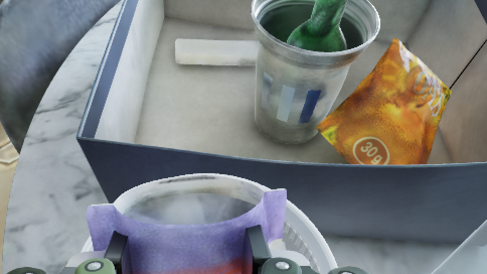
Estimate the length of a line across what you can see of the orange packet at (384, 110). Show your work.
Real size ≈ 8.1 cm
Edges: (357, 86), (430, 151)
Apparent size = √((430 - 357)² + (151 - 86)²) = 98 px
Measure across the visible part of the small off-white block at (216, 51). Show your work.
Real size ≈ 2.9 cm
Edges: (216, 40), (216, 65)
Apparent size = 65 - 40 = 25 px
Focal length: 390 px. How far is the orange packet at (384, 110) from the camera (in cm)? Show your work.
Depth = focal length × real size / apparent size = 390 × 8.1 / 98 = 32.2 cm
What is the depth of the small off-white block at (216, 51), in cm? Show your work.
Depth = focal length × real size / apparent size = 390 × 2.9 / 25 = 45.2 cm
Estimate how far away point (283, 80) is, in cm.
31.8
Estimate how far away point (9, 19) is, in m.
0.472
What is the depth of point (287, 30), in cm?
36.3
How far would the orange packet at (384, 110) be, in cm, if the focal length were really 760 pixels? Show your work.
Depth = focal length × real size / apparent size = 760 × 8.1 / 98 = 62.8 cm
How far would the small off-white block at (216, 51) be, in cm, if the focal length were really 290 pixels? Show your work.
Depth = focal length × real size / apparent size = 290 × 2.9 / 25 = 33.6 cm
